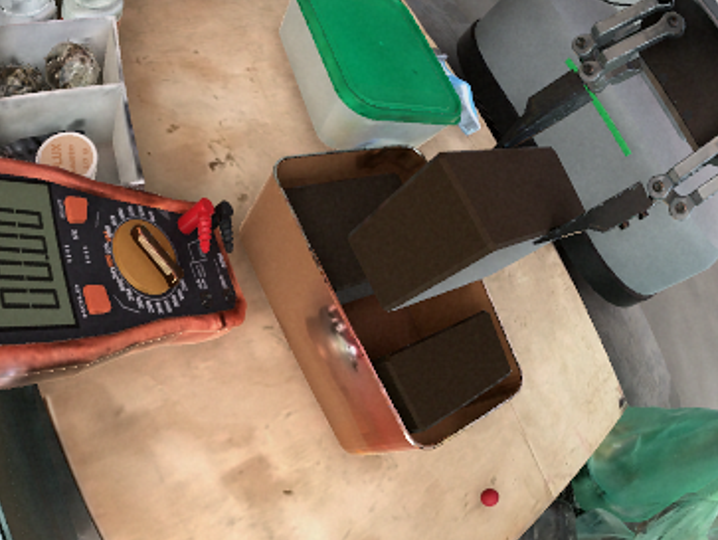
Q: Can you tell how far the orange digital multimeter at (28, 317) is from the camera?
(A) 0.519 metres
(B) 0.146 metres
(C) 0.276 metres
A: B
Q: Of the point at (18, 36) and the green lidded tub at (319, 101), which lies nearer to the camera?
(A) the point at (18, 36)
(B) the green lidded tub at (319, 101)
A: A
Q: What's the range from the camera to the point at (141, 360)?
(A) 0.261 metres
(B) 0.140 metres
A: A
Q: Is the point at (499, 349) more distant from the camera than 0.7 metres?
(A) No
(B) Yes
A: A
